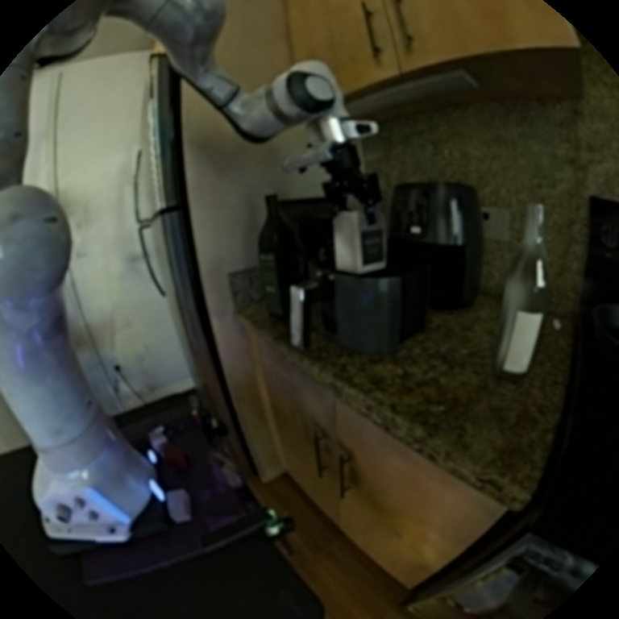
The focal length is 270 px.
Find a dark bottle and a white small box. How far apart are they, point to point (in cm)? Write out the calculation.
Dark bottle: pixel (275, 265), depth ≈ 60.0 cm
White small box: pixel (352, 234), depth ≈ 50.1 cm
Difference across the image ≈ 16.8 cm
Depth difference = 60.0 - 50.1 = 9.9 cm
Distance = √(difference across the image² + depth difference²) = √(16.8² + 9.9²) = 19.5 cm
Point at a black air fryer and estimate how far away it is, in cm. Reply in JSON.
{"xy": [424, 216], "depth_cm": 55.5}
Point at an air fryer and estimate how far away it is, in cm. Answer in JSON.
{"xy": [399, 293], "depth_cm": 42.3}
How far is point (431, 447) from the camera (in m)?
0.278
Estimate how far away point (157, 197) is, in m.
0.598
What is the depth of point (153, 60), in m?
0.427
